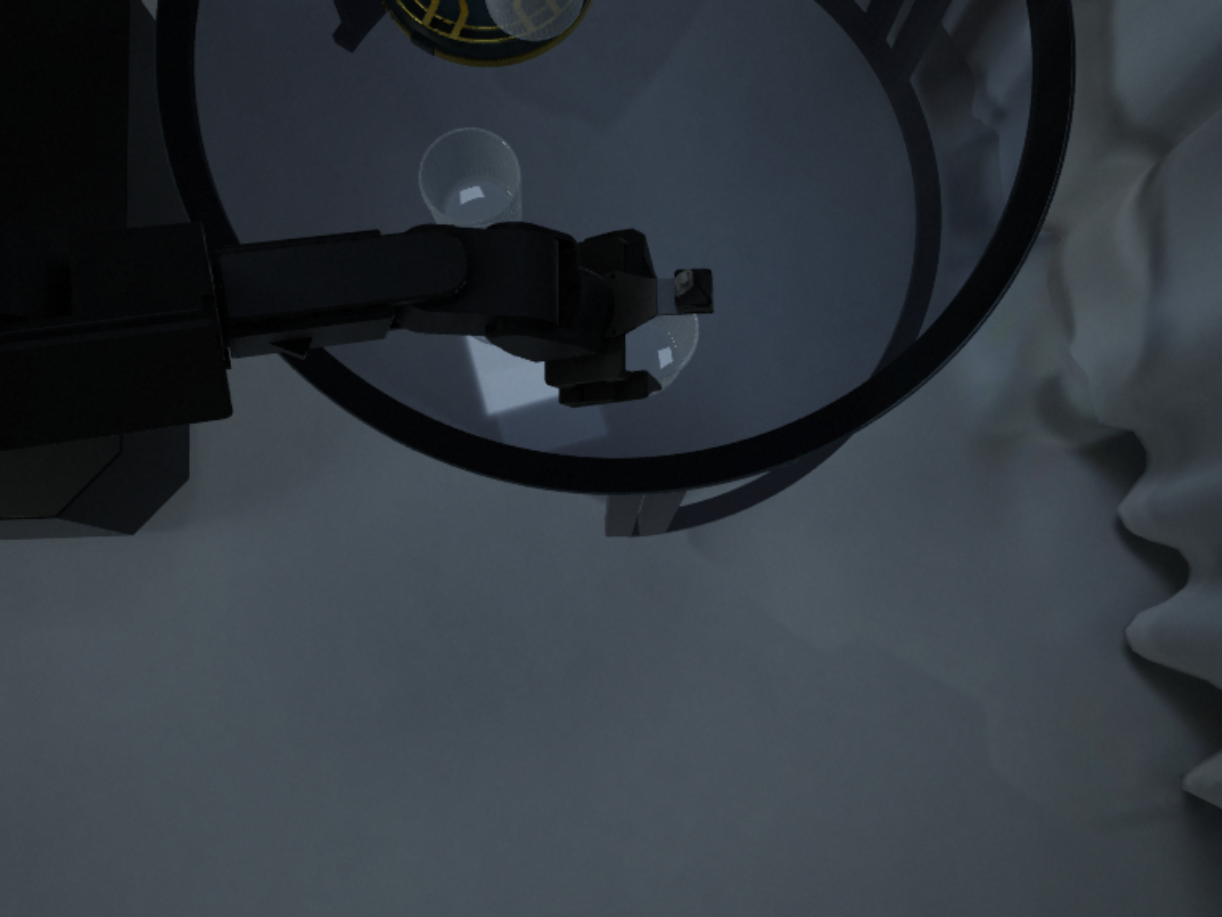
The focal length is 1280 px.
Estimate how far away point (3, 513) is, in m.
1.226
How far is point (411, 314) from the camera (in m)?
0.812
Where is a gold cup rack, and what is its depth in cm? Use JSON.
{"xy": [497, 64], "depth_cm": 109.4}
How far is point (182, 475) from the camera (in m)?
1.417
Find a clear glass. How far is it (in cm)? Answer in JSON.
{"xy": [470, 195], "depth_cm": 107.6}
